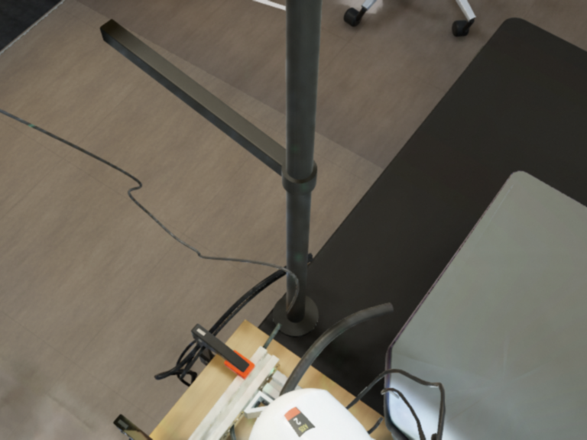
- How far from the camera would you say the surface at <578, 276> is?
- 1057 mm or so.
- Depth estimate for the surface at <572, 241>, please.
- Roughly 1086 mm.
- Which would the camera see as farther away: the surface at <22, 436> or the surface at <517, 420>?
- The surface at <22, 436>, it's more distant.
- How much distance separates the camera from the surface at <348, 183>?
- Around 2153 mm.
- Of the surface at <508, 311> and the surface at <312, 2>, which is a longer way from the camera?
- the surface at <508, 311>
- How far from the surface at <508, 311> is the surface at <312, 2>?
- The distance is about 635 mm.
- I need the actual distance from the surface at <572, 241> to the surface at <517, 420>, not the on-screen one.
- About 304 mm, straight-line.
